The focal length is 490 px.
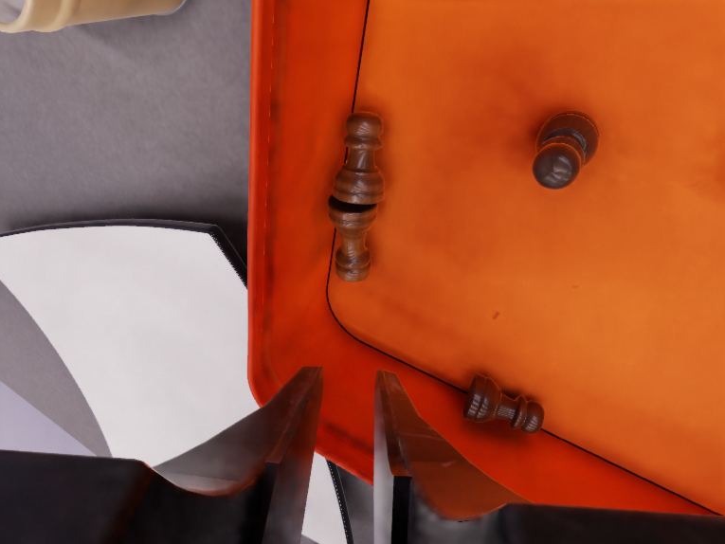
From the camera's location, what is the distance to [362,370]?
0.661 ft

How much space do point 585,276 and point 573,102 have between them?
0.175 feet

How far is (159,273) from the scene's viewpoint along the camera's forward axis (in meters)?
0.24

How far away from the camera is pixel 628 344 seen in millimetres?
158

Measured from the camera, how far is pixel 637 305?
0.15m

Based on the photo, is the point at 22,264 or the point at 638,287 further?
the point at 22,264

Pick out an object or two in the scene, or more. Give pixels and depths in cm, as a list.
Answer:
- dark chess pawn [356,190]: 15.6 cm
- dark chess rook [352,257]: 17.7 cm

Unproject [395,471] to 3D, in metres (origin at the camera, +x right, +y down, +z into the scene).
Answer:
(0.005, 0.033, 0.081)

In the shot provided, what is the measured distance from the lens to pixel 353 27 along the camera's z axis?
139 millimetres

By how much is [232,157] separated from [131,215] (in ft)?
0.28

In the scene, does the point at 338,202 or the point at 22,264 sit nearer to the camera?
the point at 338,202

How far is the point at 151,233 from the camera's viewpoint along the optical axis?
0.709 feet

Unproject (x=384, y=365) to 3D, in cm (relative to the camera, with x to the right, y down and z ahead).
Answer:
(0.9, 3.9, 20.6)

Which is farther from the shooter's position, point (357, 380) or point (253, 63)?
point (357, 380)

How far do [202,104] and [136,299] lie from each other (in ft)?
0.42

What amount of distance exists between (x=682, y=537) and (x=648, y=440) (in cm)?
16.7

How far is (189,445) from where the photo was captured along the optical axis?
332 millimetres

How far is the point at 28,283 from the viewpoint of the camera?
0.30 m
